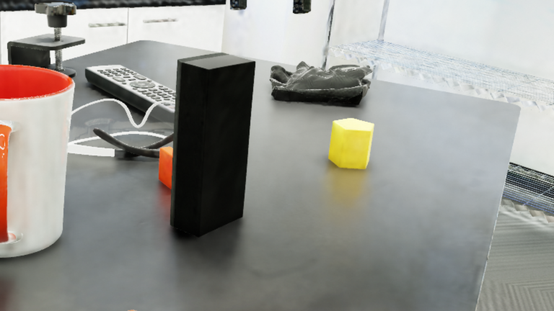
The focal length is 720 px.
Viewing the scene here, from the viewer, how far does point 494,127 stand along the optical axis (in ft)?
2.889

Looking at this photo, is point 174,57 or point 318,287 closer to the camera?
point 318,287

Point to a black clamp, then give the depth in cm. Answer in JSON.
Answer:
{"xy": [30, 51], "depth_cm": 92.1}

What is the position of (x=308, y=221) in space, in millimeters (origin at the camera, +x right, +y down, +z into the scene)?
(25, 52, 569)

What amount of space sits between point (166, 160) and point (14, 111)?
7.29 inches

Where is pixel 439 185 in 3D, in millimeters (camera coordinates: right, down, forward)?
(152, 28, 673)

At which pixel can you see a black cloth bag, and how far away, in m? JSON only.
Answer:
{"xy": [318, 88], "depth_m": 0.905}

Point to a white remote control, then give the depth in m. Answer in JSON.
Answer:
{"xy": [125, 83], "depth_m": 0.827}

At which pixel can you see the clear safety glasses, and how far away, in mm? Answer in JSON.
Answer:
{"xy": [118, 115], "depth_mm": 707}

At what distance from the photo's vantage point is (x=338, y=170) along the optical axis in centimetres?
68.5

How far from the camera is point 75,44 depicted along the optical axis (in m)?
0.906

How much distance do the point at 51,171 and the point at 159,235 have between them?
94mm

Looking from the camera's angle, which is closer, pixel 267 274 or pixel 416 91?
pixel 267 274

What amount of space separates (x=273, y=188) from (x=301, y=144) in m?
0.130

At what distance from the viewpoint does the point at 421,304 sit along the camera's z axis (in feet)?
1.523

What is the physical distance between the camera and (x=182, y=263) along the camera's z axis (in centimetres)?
48.6

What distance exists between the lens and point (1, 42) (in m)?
2.109

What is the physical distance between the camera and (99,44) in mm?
2376

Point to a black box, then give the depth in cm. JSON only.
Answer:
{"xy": [228, 103], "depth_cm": 50.7}

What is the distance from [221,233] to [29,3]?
1.821m

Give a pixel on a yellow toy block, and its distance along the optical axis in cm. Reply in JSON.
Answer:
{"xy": [357, 138], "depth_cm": 68.3}

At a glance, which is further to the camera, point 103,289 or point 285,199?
point 285,199

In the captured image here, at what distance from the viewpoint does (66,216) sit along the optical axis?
0.537 meters
